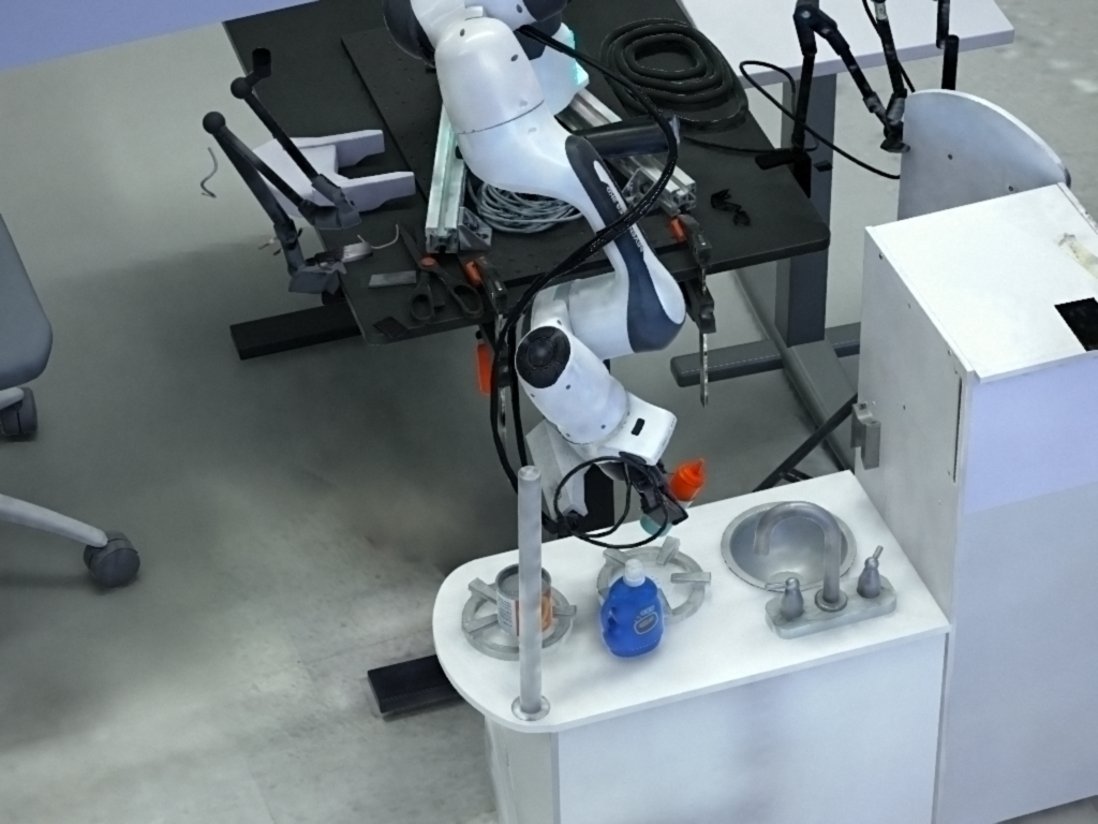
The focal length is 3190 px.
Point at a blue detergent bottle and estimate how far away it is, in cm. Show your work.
Pixel: (635, 621)
Edge pixels: (599, 616), (662, 616)
Size in the image = 662 − 599 = 63 px
Actual size ≈ 7.5 cm
Depth = focal length × actual size ÷ size in the image = 3190 × 7.5 ÷ 63 = 379.8 cm
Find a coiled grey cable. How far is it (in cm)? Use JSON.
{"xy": [532, 208], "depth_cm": 396.4}
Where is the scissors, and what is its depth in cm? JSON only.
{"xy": [423, 260], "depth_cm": 390.9}
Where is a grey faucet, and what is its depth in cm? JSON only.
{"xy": [791, 510], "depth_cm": 369.1}
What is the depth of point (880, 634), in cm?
376.0
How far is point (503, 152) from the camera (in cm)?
353.1
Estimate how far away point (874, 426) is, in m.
3.845
